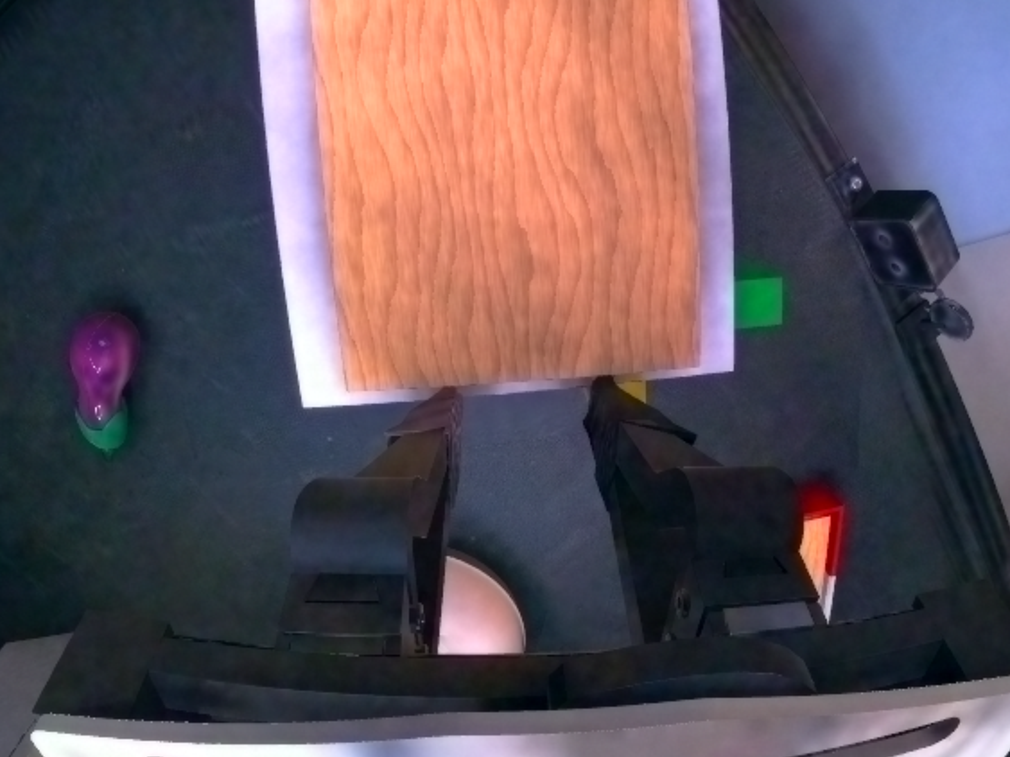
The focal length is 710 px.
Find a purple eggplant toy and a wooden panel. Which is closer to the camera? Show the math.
Purple eggplant toy: pixel (113, 350), depth ≈ 32.8 cm
Wooden panel: pixel (463, 61), depth ≈ 16.0 cm
Depths: 16.0 < 32.8
Answer: wooden panel
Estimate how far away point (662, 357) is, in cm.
17.5
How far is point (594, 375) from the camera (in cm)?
17.6
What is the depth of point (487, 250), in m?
0.169
